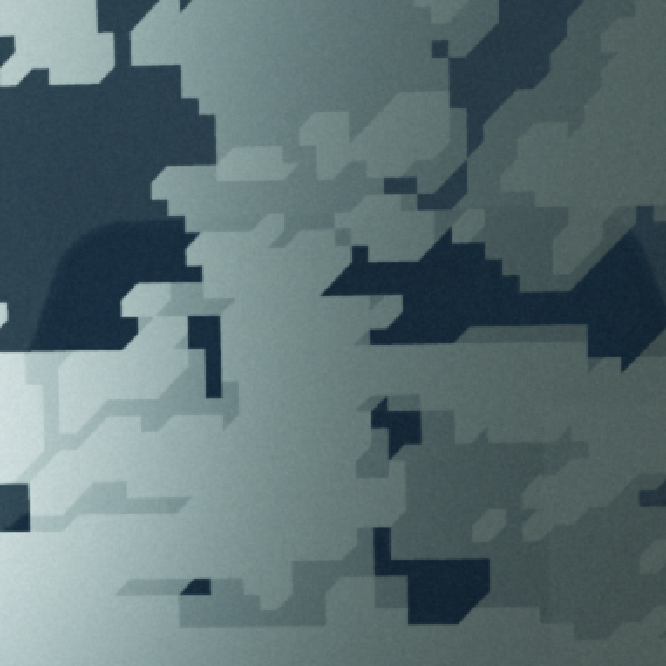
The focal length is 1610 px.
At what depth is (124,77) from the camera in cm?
9.8

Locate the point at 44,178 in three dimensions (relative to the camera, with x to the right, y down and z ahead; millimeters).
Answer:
(-17, -9, 98)

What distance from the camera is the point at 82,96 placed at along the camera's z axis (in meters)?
0.098

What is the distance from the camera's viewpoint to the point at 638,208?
9.6cm

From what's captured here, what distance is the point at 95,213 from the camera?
9.8 cm

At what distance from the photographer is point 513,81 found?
97 mm

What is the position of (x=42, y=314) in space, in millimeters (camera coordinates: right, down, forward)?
(-18, -1, 98)

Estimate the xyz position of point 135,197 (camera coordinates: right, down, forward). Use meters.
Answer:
(-0.012, -0.008, 0.098)

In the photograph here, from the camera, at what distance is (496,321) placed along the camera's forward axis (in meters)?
0.097

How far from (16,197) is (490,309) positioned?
29 millimetres

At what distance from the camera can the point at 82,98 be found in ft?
0.322

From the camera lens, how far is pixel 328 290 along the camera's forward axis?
0.319 ft

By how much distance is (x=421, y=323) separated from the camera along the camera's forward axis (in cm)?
9.7
